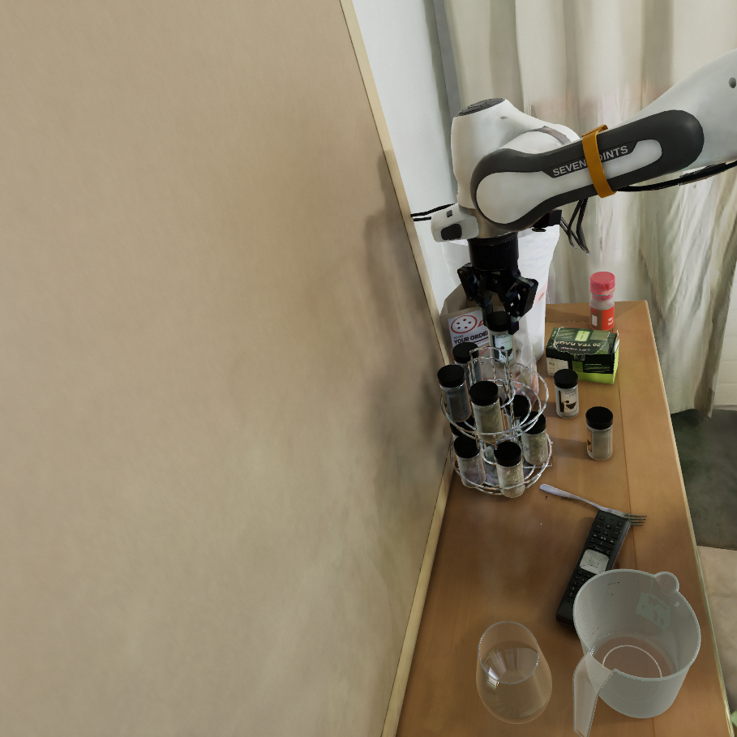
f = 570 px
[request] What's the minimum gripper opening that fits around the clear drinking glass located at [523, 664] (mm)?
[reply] 90mm
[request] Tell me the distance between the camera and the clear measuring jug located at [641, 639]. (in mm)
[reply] 747mm
